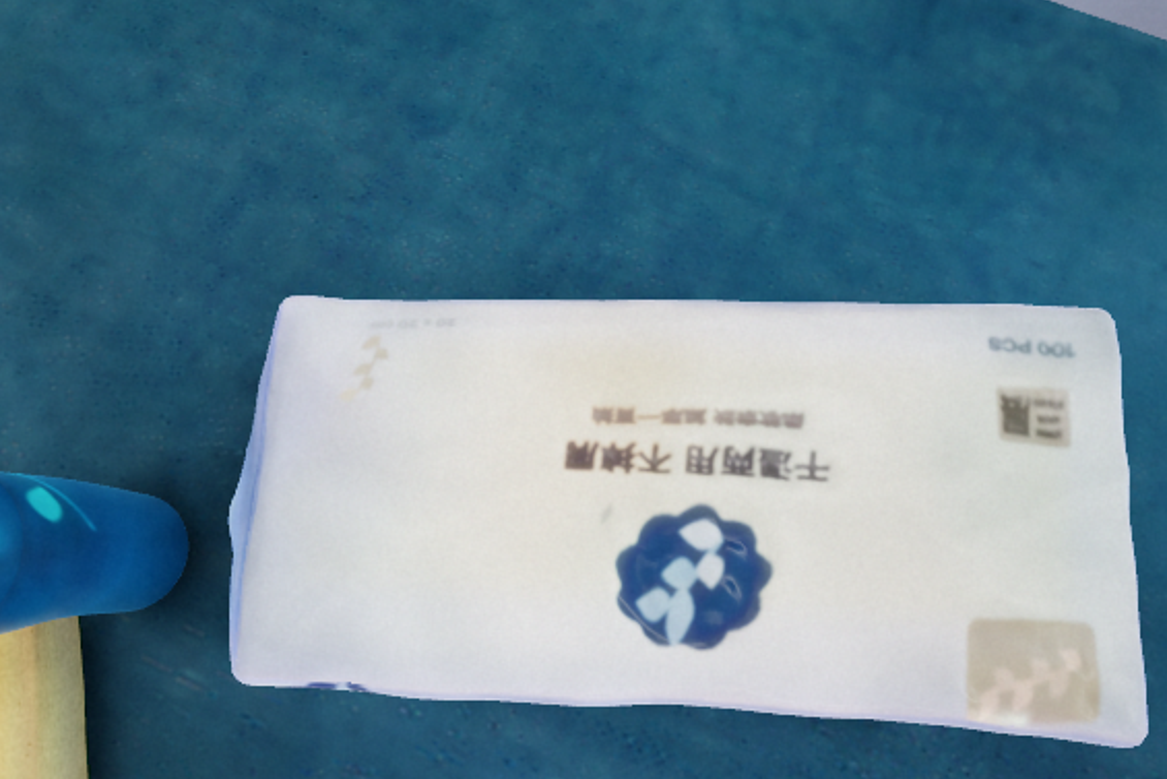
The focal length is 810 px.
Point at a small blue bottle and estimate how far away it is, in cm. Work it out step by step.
Position in the image: (13, 554)
Edges: (25, 475), (25, 628)
Size in pixels = 628 - 475 = 153 px
Actual size ≈ 3.8 cm
Distance = focal length · actual size / size in pixels = 810 · 3.8 / 153 = 20.1 cm
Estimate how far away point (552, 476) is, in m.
0.186
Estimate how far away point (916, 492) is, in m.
0.183
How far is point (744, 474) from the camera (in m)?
0.185
